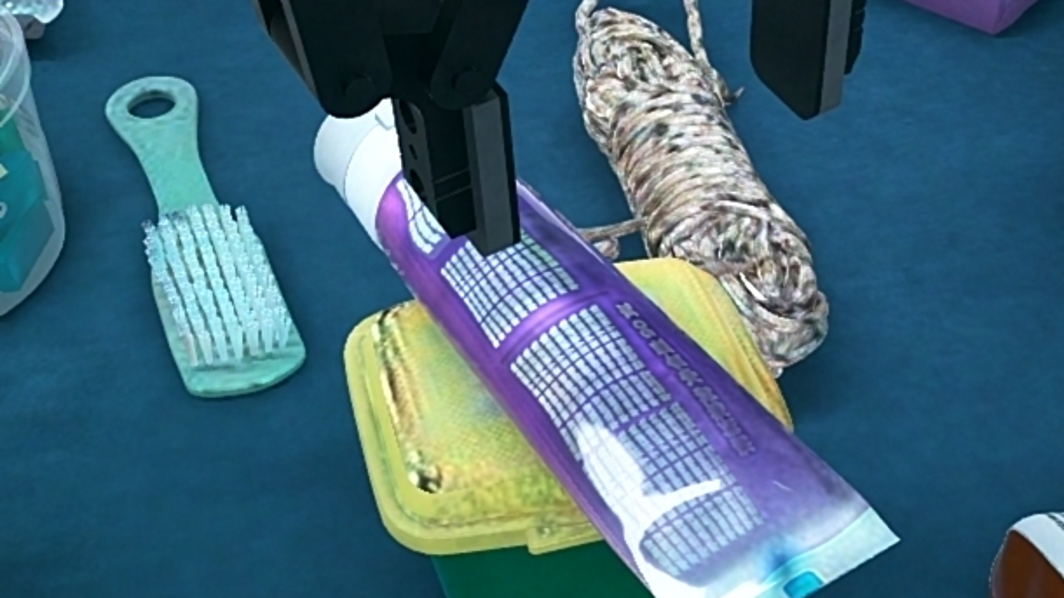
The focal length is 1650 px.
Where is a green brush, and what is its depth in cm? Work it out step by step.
Location: (236, 347)
Endpoints: (148, 255), (245, 215)
Size in the image = √((245 - 148)² + (255 - 215)²) = 105 px
Real size ≈ 3.2 cm
Depth = focal length × real size / size in the image = 1650 × 3.2 / 105 = 50.3 cm
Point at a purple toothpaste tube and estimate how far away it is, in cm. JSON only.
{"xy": [703, 494], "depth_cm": 31.6}
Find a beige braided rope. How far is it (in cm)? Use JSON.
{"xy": [663, 84], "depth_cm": 51.6}
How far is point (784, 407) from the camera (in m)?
0.364
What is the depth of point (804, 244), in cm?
47.4
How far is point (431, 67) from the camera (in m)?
0.259
